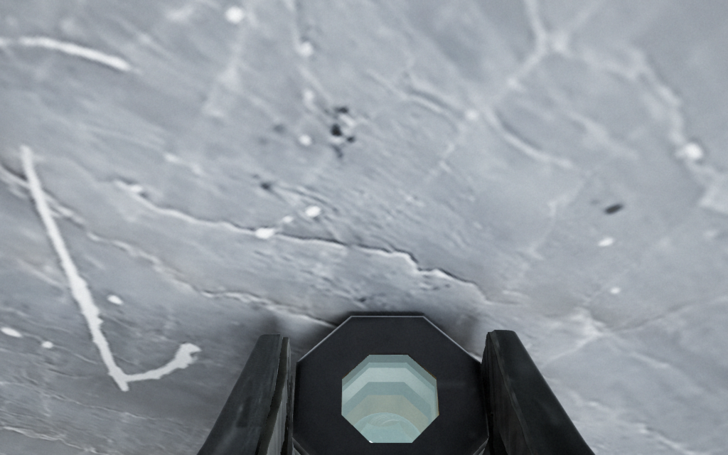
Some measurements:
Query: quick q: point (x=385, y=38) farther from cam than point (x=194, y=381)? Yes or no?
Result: no
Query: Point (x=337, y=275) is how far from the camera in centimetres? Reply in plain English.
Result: 13.0 centimeters.
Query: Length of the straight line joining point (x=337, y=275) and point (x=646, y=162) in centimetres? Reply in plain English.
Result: Around 5.6 centimeters.
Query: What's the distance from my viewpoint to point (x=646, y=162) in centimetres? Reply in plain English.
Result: 11.1 centimeters, roughly.
